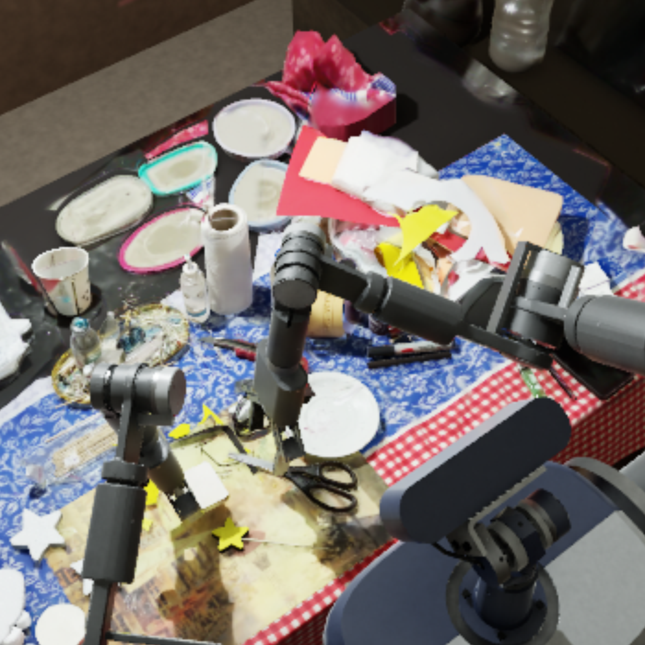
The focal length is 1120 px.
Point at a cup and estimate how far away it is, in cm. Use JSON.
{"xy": [56, 284], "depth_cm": 182.5}
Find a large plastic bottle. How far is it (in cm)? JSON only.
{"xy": [518, 21], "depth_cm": 236.0}
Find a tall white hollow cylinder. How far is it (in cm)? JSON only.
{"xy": [222, 218], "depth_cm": 179.7}
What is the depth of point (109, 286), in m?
1.938
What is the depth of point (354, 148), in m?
1.946
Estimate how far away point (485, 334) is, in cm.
141.5
